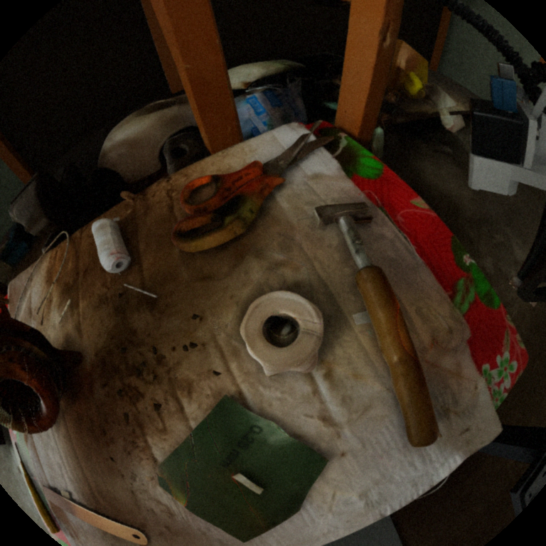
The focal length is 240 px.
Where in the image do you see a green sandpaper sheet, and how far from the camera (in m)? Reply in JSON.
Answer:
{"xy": [284, 477], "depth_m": 0.131}

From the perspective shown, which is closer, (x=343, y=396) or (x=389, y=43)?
(x=343, y=396)

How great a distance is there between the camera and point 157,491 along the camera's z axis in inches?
4.94

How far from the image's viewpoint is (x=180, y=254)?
0.218 metres

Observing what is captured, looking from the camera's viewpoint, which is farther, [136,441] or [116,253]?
[116,253]

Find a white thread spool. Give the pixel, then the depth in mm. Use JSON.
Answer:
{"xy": [116, 261], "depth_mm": 194}

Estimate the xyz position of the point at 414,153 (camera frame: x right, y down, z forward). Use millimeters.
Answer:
(556, -470, 735)

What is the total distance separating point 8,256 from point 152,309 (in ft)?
2.033

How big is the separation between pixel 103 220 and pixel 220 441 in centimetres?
24.4

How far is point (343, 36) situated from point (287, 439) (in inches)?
52.98

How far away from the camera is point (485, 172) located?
0.258 ft

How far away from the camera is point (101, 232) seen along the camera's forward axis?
200 mm

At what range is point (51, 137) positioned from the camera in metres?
0.490

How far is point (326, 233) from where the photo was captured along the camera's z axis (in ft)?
0.708

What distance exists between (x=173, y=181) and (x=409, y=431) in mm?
349

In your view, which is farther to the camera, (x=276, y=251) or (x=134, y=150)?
(x=134, y=150)

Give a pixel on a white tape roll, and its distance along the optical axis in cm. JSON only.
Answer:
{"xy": [289, 338], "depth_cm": 17.7}

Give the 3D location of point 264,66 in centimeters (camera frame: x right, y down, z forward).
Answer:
(-2.1, -47.7, 40.3)

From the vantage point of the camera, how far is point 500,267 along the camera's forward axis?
0.517 meters

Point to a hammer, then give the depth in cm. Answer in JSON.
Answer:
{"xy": [392, 339], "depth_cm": 15.1}

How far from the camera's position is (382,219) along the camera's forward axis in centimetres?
21.9
